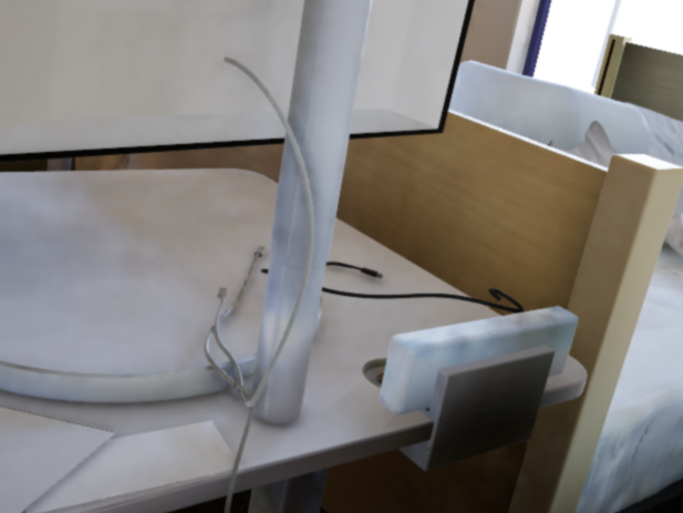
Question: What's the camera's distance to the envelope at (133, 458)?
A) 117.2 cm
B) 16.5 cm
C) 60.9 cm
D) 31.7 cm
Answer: C

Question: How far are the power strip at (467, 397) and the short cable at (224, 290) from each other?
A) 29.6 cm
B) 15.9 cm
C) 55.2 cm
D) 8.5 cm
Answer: A

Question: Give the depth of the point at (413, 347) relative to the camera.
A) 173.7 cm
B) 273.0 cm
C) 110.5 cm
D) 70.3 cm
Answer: D

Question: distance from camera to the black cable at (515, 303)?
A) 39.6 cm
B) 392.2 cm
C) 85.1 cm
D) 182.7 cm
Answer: C

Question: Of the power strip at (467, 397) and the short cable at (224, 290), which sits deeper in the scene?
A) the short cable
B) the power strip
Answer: A

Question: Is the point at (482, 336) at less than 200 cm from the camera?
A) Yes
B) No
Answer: A

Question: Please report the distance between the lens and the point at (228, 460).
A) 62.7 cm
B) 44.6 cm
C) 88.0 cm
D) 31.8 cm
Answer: A

